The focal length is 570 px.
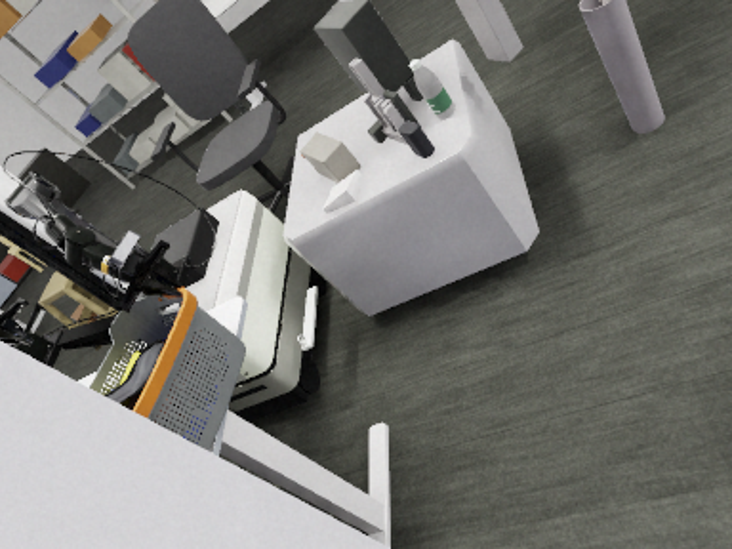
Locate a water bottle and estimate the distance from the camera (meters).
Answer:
(437, 98), 1.653 meters

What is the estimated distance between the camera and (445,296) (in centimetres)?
203.9

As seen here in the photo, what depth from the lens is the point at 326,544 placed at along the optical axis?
1.180 metres

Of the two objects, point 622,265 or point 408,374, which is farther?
point 408,374

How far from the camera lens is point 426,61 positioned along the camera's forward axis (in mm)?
1988

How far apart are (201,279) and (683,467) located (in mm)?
1478

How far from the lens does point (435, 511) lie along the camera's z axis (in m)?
1.585

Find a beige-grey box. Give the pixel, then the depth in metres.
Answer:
(330, 155), 1.757 metres

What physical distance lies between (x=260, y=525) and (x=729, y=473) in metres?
0.993

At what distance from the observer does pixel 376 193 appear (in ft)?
5.544

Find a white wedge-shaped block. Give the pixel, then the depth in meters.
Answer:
[347, 193], 1.708 meters

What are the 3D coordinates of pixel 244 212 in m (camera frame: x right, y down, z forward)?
(-0.453, -0.231, 2.115)

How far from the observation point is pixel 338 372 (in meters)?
2.127

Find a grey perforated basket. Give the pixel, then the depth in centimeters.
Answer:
(189,321), 109.1 centimeters

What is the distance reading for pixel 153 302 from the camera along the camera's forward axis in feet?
4.006

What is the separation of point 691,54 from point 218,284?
1808 millimetres

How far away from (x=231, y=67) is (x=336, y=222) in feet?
4.642

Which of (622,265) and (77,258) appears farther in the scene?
(622,265)

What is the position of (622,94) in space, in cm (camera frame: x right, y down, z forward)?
(81.3, -57.3, 185.5)

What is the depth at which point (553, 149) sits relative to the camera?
7.076 feet

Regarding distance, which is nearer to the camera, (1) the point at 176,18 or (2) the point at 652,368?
(2) the point at 652,368
